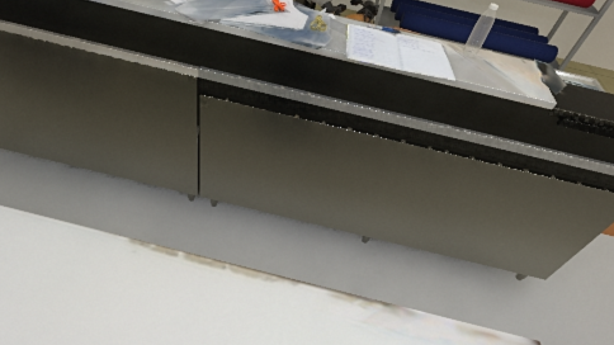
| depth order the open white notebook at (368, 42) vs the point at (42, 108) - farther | the point at (42, 108) |
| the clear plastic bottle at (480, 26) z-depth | 1.60 m |
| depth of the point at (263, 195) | 2.20 m |
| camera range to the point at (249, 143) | 1.94 m |
